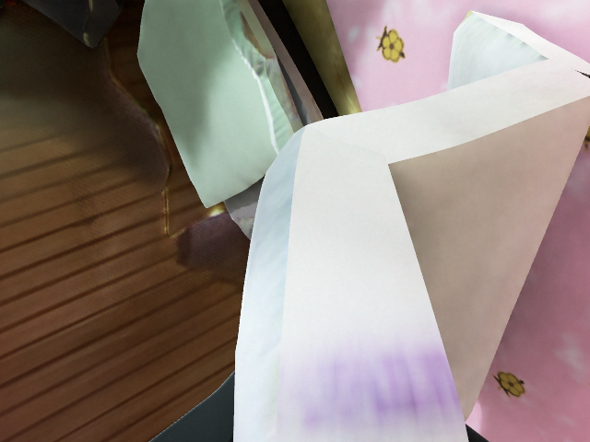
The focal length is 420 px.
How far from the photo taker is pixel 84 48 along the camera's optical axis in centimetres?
49.4

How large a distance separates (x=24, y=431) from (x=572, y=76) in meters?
0.510

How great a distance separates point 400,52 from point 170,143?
330 mm

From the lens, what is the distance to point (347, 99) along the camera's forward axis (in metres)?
0.342

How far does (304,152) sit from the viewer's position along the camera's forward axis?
97 mm

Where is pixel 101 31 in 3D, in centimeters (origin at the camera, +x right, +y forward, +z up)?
(-20.9, 45.3, 20.5)

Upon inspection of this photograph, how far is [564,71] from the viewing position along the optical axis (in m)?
0.137

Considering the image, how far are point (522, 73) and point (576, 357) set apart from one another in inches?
7.79

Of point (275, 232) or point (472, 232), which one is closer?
point (275, 232)

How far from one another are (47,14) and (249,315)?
20.11 inches

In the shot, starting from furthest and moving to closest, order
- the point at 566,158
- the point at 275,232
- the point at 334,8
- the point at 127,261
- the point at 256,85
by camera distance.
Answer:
the point at 127,261, the point at 334,8, the point at 256,85, the point at 566,158, the point at 275,232

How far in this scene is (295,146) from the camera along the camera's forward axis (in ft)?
0.332

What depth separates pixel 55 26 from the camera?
1.590 feet

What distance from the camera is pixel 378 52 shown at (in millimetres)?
289

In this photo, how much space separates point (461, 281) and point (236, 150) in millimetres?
226

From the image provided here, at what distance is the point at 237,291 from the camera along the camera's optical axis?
0.519m

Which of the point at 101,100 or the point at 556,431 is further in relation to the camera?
the point at 101,100

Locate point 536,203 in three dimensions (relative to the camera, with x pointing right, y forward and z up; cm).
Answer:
(8.6, 14.9, 0.6)

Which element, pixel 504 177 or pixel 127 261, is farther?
pixel 127 261

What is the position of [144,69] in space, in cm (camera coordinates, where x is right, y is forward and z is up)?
(-16.6, 46.3, 16.7)

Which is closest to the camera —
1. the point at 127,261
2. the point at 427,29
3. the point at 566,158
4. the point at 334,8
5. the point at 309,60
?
the point at 566,158

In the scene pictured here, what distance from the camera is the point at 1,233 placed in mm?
428

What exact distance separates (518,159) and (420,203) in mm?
38
